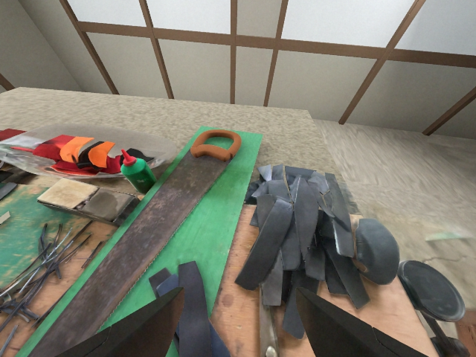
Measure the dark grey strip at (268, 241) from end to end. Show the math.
True span ~ 16.7 cm
Edge pixels: (245, 289), (288, 202)
Span in pixels = sqrt((288 - 245)**2 + (289 - 202)**2) = 97 px
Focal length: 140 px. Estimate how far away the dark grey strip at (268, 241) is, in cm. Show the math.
Depth = focal length * true span / span in pixels = 140 * 16.7 / 97 = 24.1 cm
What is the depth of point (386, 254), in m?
0.23
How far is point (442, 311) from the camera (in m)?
0.26
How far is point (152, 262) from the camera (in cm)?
24.8
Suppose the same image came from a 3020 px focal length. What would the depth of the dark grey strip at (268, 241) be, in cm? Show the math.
Depth = focal length * true span / span in pixels = 3020 * 16.7 / 97 = 519.9 cm
